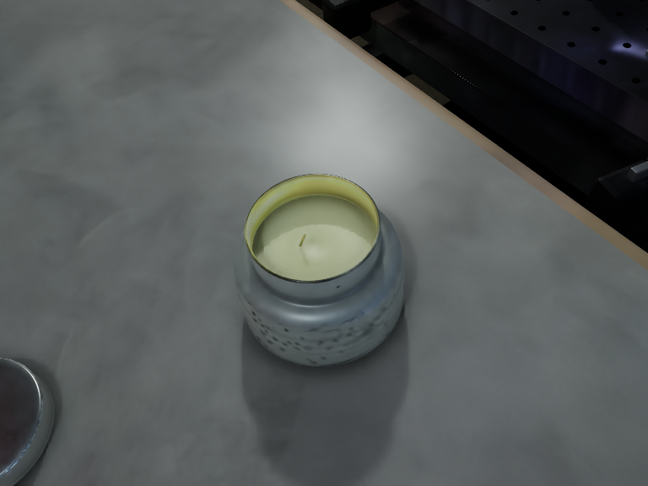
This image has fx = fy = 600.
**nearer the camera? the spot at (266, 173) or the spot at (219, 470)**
The spot at (219, 470).

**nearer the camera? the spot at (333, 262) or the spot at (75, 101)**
The spot at (333, 262).

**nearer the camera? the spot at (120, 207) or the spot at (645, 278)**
The spot at (645, 278).

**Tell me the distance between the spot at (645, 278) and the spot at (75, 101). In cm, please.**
Approximately 37 centimetres.

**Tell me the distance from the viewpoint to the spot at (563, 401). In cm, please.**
Approximately 27 centimetres.

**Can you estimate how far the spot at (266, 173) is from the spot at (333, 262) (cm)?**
Approximately 11 centimetres.

